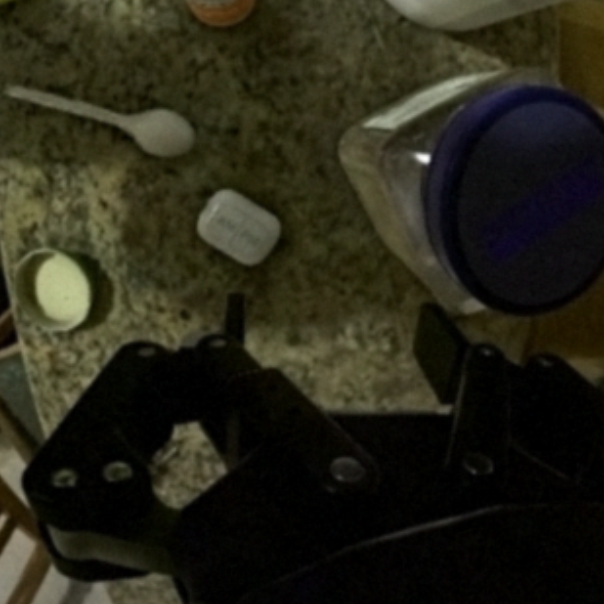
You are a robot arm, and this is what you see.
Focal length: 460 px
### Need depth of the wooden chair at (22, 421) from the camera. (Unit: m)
0.793 metres

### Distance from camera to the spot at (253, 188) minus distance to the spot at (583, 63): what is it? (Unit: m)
-0.066 metres

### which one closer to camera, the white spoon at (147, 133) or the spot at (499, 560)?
The spot at (499, 560)

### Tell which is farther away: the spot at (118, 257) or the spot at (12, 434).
The spot at (12, 434)

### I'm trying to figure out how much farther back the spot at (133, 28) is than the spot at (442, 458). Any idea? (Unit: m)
0.205 metres

